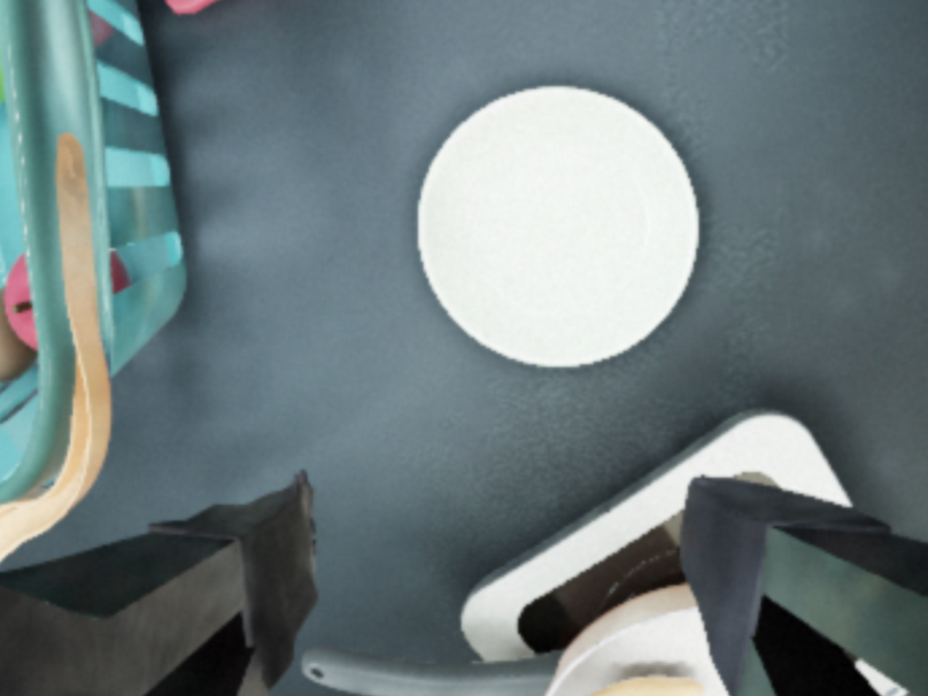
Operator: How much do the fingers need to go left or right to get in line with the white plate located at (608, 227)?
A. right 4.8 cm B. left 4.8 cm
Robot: A
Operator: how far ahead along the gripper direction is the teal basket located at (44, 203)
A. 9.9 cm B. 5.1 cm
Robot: B
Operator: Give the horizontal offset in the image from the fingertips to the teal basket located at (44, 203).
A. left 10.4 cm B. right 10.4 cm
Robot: A
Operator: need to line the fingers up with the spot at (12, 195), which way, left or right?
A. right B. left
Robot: B
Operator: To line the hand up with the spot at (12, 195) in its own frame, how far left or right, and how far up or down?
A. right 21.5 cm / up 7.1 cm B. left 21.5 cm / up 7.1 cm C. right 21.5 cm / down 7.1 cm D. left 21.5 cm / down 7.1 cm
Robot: B
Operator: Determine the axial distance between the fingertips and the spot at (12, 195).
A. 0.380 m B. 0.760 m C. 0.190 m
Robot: C
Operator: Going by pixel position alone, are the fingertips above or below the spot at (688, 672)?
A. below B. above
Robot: B
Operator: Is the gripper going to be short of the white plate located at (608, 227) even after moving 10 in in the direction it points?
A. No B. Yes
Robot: A
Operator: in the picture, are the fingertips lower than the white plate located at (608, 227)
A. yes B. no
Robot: A
